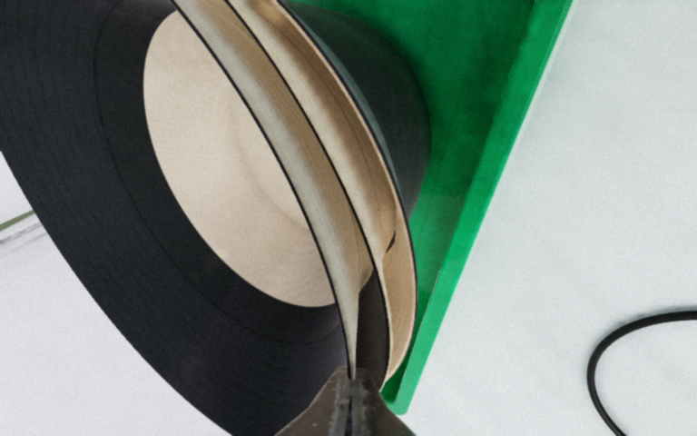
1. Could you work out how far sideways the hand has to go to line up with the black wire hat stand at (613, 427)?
Laterally, the black wire hat stand at (613, 427) lies away from the gripper tips by 17.4 cm right.
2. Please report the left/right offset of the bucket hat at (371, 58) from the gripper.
The sideways correction needed to align the end effector with the bucket hat at (371, 58) is 0.6 cm right.
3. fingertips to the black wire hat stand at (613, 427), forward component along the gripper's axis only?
Ignoring sideways offset, the black wire hat stand at (613, 427) is ahead of the fingertips along the tool axis by 6.9 cm.
